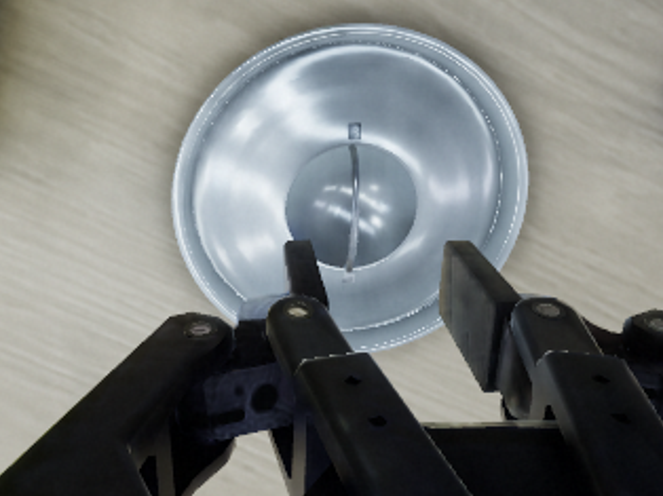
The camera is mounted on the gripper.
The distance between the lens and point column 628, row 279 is 0.259 m.
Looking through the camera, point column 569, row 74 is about 0.224 m away.
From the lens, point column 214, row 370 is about 0.112 m away.
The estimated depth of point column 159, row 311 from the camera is 0.242 m.
